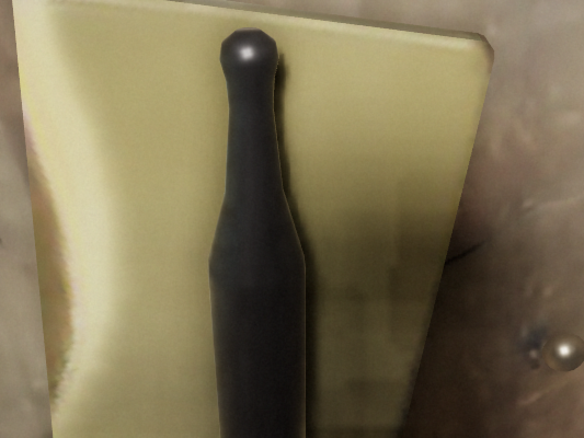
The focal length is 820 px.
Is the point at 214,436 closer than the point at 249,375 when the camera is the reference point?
No

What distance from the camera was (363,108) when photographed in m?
0.102

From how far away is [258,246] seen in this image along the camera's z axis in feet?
0.325

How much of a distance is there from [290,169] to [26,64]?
3.5 centimetres

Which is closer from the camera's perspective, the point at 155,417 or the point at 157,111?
the point at 157,111

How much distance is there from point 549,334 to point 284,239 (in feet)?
0.166

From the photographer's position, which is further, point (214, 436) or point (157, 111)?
point (214, 436)

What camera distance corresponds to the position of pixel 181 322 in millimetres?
119

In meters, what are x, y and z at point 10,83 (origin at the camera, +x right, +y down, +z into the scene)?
(-0.036, -0.017, 0.104)

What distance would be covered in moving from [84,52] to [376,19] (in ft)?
0.116

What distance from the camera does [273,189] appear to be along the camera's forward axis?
9.8 centimetres

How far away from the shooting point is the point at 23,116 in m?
0.102

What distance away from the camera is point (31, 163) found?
10.5 centimetres

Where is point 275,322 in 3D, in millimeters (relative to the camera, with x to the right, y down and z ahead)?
(-2, 13, 104)

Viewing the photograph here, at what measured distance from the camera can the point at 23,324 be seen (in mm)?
124

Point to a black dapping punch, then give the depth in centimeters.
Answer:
[270, 309], 10.3 centimeters

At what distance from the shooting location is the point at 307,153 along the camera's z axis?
0.105 metres

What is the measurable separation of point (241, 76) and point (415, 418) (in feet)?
0.235
